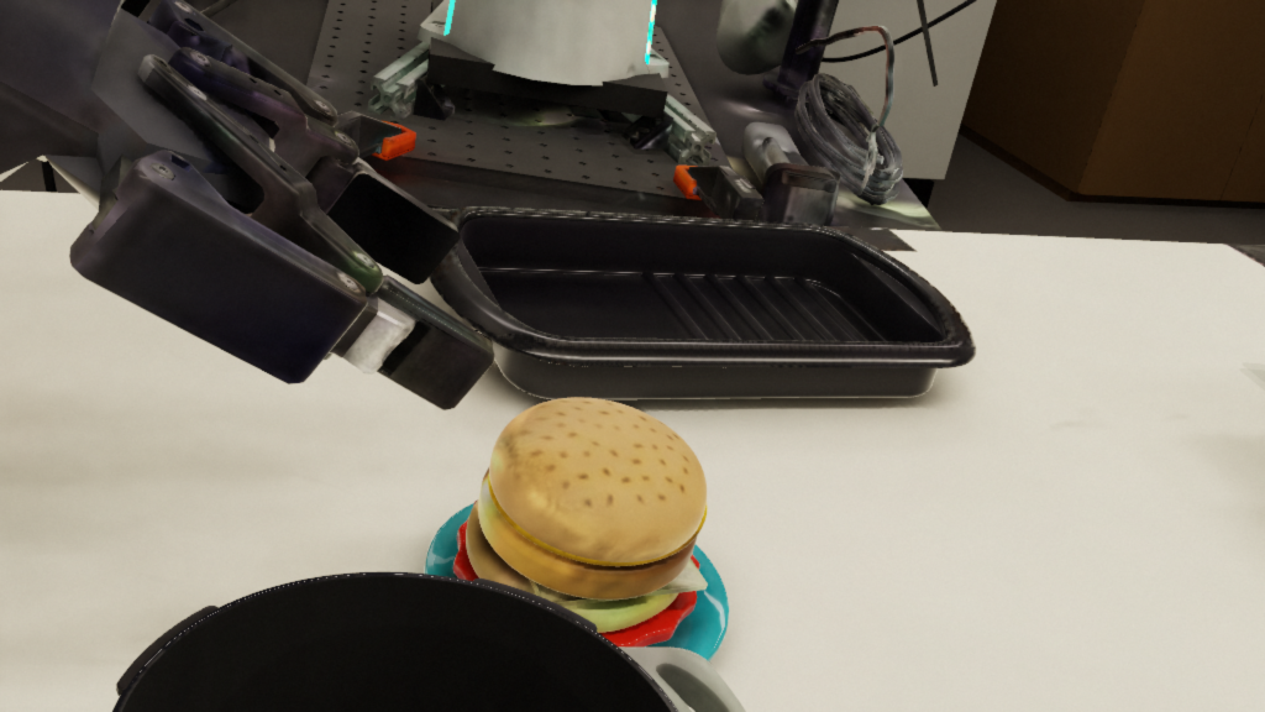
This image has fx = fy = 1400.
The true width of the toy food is 6.5 centimeters.
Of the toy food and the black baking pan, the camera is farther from the black baking pan.
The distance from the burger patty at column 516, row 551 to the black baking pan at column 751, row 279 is 35.2 centimeters.
